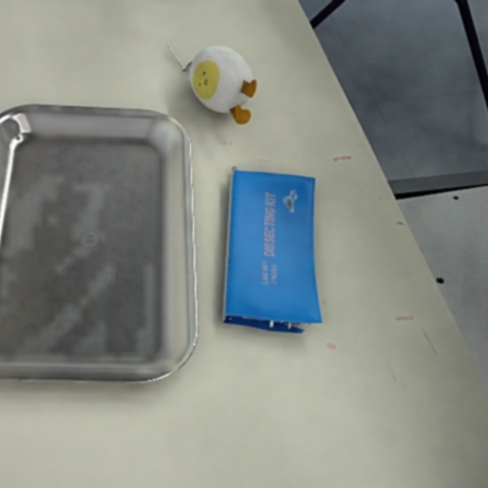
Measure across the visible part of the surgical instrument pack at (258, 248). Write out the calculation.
Physical span ≈ 8.7 cm
Edge pixels: (226, 247), (314, 252)
Span in the image = √((314 − 226)² + (252 − 247)²) = 88 px
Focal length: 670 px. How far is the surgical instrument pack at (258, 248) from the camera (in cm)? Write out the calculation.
Depth = focal length × physical span ÷ span in the image = 670 × 8.7 ÷ 88 = 66.2 cm
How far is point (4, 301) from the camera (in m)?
0.600
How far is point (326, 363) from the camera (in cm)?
59.3
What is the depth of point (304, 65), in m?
0.814
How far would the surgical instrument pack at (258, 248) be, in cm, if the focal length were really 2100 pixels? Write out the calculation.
Depth = focal length × physical span ÷ span in the image = 2100 × 8.7 ÷ 88 = 207.6 cm
